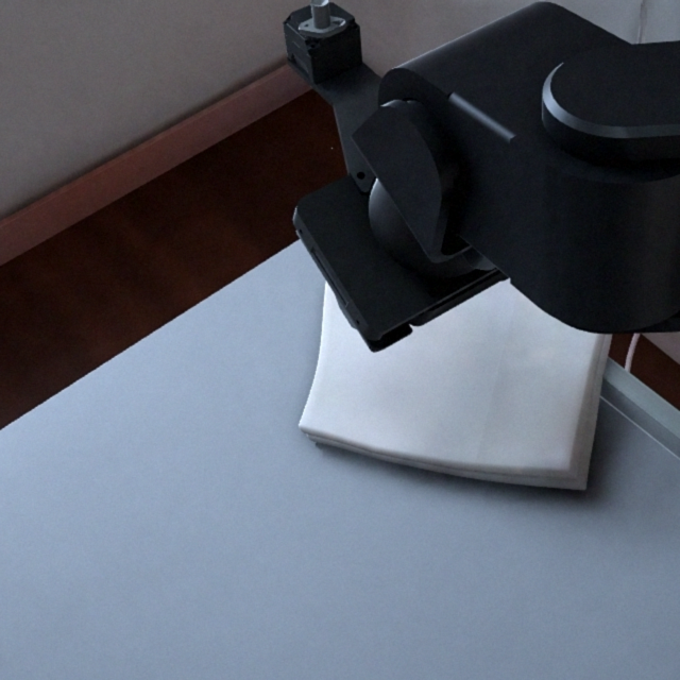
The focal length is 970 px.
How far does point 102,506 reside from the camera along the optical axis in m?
0.612

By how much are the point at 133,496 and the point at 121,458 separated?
0.029 metres

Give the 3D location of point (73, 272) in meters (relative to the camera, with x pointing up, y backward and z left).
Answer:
(0.116, -1.668, 0.456)

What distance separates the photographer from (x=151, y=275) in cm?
165.7

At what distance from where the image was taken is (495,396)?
0.619 metres

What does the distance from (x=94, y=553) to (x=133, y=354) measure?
0.146m

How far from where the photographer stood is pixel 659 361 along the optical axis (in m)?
1.518

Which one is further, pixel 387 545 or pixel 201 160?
pixel 201 160

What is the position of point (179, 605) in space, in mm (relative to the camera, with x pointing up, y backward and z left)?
(-156, -573, 95)

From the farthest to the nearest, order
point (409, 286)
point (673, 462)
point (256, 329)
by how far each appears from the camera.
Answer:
point (256, 329)
point (673, 462)
point (409, 286)

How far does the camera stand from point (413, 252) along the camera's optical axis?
0.379m

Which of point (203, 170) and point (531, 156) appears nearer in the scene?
point (531, 156)

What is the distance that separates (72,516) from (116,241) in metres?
1.154

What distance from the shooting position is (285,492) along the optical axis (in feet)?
2.008

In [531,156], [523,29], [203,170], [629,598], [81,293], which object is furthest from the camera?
[203,170]

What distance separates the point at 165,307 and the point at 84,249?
0.204m

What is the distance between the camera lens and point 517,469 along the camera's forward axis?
1.950 feet

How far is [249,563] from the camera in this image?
586mm

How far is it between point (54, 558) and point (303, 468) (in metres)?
0.161

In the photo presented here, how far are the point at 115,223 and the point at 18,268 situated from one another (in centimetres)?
18.3

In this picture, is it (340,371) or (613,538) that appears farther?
(340,371)

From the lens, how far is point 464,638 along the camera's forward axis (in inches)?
21.87

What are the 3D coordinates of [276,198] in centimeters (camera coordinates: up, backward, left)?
(25.5, -174.8, 11.4)
